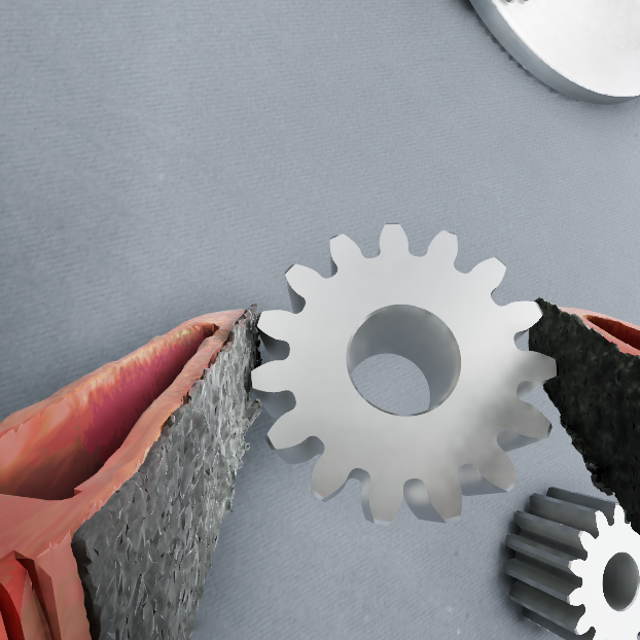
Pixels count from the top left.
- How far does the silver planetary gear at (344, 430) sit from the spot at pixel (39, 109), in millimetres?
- 109 millimetres
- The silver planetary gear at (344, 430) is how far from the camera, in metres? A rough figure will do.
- 0.07 metres
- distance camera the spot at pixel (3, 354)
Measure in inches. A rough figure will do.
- 5 inches
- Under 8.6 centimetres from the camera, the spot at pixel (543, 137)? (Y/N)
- N
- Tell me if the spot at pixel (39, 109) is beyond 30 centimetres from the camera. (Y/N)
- N
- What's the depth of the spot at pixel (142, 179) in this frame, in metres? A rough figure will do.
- 0.13 metres
